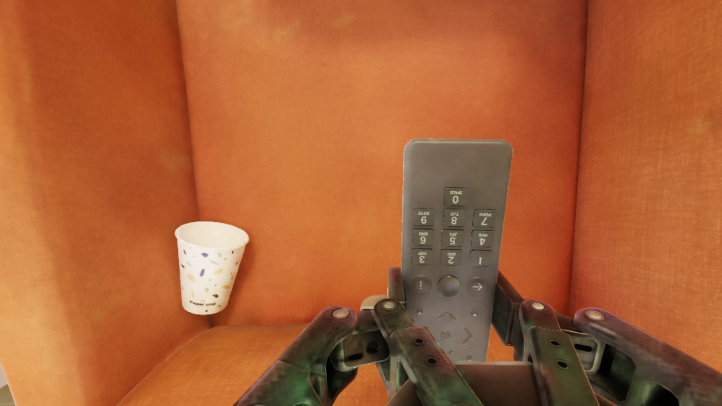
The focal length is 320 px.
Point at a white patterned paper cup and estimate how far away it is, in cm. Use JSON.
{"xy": [215, 263], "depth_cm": 40.4}
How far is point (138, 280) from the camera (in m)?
0.37
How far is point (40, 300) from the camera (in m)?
0.29
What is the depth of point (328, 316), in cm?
11.5
